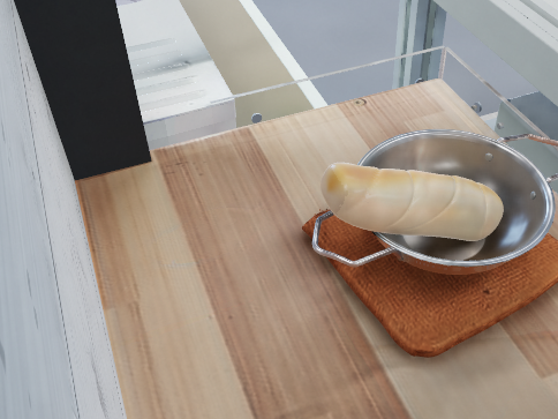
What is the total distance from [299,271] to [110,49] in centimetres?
14.7

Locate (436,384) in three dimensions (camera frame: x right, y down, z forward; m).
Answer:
(0.066, 0.074, 0.284)

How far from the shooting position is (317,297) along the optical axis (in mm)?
321

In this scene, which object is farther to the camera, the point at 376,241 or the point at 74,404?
the point at 376,241

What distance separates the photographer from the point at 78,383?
166mm

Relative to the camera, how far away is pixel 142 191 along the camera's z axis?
0.381m

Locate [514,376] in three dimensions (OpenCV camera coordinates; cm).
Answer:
(10.0, 7.1, 28.5)

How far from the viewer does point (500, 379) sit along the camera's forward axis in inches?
11.21

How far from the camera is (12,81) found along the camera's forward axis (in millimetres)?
209

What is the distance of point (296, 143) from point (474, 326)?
6.32 inches

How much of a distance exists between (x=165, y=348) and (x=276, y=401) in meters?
0.057

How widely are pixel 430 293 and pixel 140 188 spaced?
171 mm

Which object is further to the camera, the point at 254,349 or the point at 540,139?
the point at 540,139

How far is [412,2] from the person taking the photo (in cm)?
73.1

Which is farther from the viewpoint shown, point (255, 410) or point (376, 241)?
point (376, 241)

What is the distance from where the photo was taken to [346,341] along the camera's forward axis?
0.993 ft

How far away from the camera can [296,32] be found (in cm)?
151.4

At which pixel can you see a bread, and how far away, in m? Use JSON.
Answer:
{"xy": [412, 196], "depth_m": 0.294}
